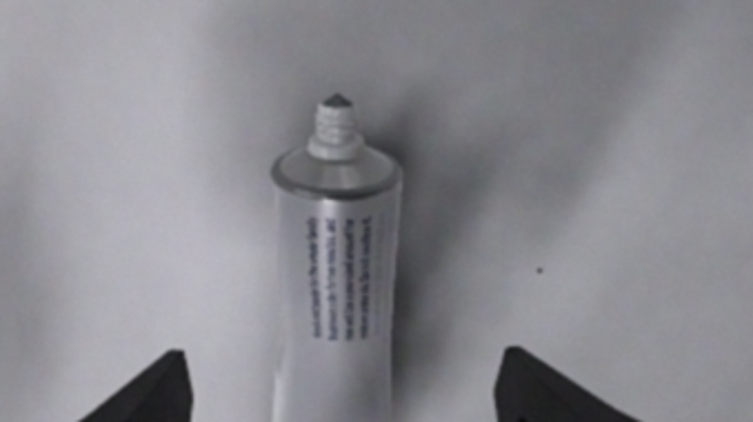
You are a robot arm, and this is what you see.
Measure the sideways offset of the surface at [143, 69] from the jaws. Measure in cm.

Just about 5.7 cm left.

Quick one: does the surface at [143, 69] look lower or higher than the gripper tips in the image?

In the image, the surface at [143, 69] appears higher than the gripper tips.

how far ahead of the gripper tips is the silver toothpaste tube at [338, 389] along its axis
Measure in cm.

3.7 cm ahead.

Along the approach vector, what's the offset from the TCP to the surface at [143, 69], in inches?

Approx. 2.8 in.

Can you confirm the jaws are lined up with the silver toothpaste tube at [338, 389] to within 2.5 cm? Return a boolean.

false

